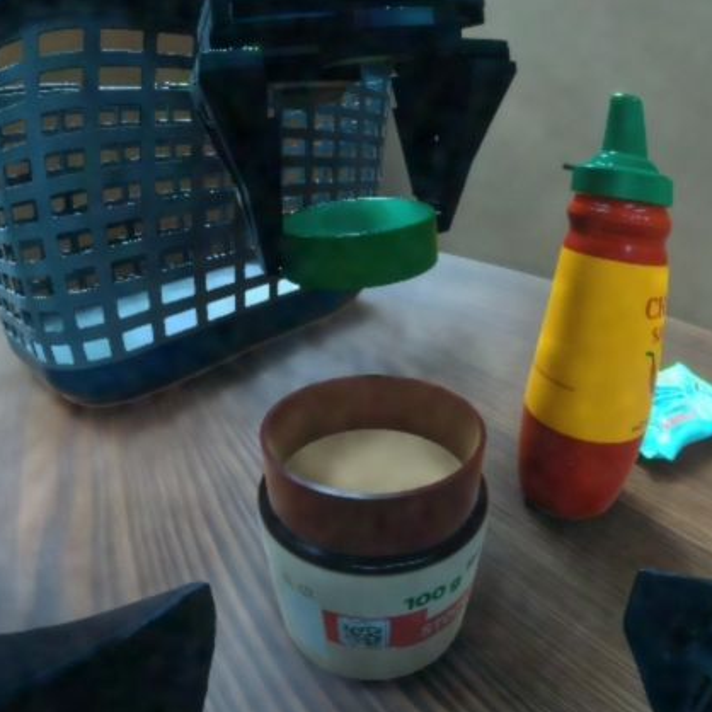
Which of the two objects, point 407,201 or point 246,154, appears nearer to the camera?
point 246,154

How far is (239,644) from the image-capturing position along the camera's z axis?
0.442ft

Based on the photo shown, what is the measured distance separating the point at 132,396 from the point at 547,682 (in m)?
0.287

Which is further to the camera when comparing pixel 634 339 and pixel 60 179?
pixel 60 179

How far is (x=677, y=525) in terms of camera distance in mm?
172

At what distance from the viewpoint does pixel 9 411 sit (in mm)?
283

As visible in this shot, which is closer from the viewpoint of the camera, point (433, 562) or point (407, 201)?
point (433, 562)

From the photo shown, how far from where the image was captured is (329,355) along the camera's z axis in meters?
0.372

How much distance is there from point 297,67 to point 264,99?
5.5 centimetres

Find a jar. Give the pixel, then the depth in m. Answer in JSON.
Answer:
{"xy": [402, 551], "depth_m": 0.097}

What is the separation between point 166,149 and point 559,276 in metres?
0.723

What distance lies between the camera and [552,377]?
0.559ft

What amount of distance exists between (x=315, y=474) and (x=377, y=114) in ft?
1.234

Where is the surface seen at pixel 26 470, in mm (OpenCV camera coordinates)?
(-200, 68, 219)

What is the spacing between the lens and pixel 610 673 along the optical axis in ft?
0.366

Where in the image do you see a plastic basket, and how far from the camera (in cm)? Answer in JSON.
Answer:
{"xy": [196, 300], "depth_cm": 29.4}

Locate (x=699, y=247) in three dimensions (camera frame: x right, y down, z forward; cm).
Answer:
(40.7, -13.2, 42.1)

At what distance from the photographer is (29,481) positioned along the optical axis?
0.690 ft

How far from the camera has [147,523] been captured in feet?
0.623
